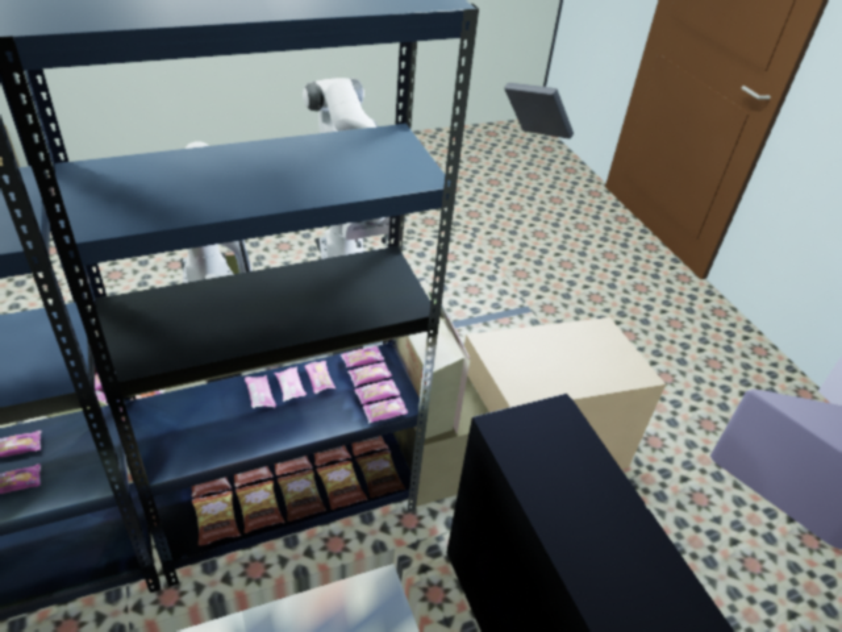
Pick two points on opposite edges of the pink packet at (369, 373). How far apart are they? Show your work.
Physical size ≈ 12.4 cm
Edge pixels: (351, 378), (386, 369)
Size in pixels = √((386 - 351)² + (378 - 369)²) = 36 px
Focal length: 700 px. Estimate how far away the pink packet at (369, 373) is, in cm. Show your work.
Depth = focal length · physical size / size in pixels = 700 · 12.4 / 36 = 241.1 cm
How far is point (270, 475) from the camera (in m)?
2.53
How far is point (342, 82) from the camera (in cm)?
241.7
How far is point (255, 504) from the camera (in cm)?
242.0
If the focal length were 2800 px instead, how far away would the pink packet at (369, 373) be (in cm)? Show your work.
Depth = focal length · physical size / size in pixels = 2800 · 12.4 / 36 = 964.4 cm
